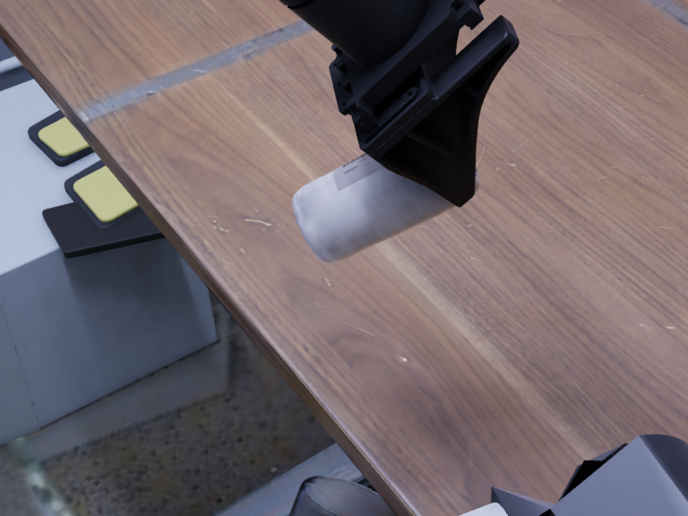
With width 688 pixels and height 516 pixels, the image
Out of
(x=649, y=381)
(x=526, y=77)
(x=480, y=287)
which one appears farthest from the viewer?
(x=526, y=77)

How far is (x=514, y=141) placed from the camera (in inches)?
46.55

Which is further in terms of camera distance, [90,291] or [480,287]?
[90,291]

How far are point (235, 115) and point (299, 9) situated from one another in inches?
17.18

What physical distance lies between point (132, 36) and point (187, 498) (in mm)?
890

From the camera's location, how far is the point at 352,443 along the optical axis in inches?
38.75

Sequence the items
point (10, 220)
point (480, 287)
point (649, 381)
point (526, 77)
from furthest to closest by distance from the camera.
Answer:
point (10, 220) > point (526, 77) > point (480, 287) > point (649, 381)

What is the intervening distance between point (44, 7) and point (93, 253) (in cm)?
69.7

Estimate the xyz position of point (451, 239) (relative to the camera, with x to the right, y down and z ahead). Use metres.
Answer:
(0.077, -0.013, 1.109)

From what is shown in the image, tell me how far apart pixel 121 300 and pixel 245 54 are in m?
0.86

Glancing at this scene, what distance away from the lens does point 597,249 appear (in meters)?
1.09

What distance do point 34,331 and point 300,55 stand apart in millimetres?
884

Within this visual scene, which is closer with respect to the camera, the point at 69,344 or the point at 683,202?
the point at 683,202

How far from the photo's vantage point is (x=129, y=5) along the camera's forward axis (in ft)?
4.42

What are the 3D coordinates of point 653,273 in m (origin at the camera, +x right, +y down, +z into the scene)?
(0.214, 0.011, 1.071)

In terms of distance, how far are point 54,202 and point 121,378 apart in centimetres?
28.9

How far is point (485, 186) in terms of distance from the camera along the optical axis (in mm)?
1148

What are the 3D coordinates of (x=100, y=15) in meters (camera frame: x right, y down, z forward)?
(-0.210, -0.209, 1.340)

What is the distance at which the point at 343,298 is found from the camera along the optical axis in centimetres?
107.4

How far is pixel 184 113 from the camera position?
1.24 metres

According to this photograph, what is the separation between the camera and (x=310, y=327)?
1.06m

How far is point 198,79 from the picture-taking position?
1266 mm

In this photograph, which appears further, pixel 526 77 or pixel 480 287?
pixel 526 77
